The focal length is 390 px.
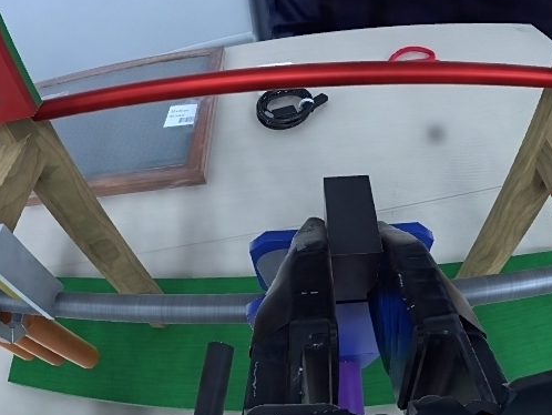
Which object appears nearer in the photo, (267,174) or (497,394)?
(497,394)

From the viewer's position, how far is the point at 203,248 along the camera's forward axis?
33.7 centimetres

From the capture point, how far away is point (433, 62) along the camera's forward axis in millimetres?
120

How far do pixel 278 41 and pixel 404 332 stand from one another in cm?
56.7

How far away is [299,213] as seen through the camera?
34.9 cm

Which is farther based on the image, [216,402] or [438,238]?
[438,238]

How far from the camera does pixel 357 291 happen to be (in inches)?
3.88

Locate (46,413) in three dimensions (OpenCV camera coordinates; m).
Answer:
(-0.191, 0.168, 0.248)

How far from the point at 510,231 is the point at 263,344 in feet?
0.559

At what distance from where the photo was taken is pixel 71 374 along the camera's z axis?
26.0cm

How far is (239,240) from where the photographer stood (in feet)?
1.109

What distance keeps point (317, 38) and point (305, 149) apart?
256 millimetres

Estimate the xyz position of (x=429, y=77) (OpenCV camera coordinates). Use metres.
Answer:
(0.052, -0.045, 0.120)

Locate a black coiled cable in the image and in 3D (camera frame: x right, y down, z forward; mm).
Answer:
(268, 118), at (-8, -97, 413)

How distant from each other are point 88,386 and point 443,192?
0.354 meters

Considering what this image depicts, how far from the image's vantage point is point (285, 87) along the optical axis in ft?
0.413

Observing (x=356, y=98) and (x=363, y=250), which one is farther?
(x=356, y=98)

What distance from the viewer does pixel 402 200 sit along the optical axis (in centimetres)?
34.6
